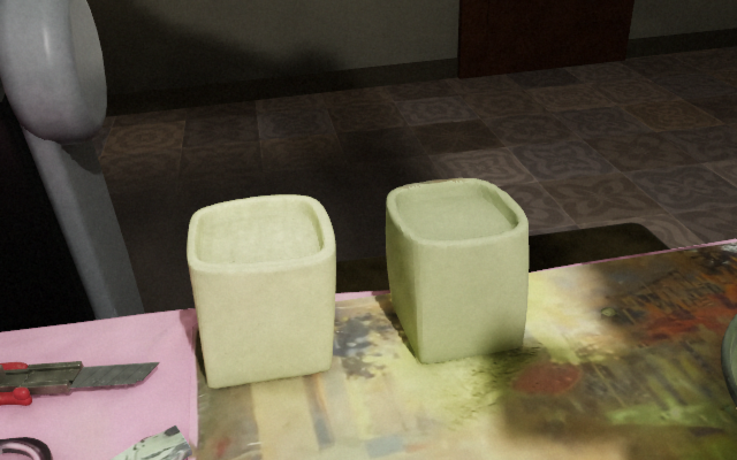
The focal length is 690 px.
Does the spot at (53, 143) appear closer to the camera than the pale green container at (460, 222) in this picture? No
From this vantage point, how far off is the red utility knife at (22, 389)? Round it. In camera coordinates, the red utility knife at (22, 389) has a depth of 17 inches.
What's the depth of the spot at (378, 215) in this frame? Round it. In camera coordinates, the spot at (378, 215) has a depth of 82 inches.
Of the spot at (358, 446) and the spot at (602, 213), which is a longer way from the camera? Between the spot at (358, 446) and the spot at (602, 213), the greater distance from the camera belongs to the spot at (602, 213).
what depth is the spot at (586, 365) at
Round it. Measured from the camera, the spot at (586, 365) is 17 inches away.
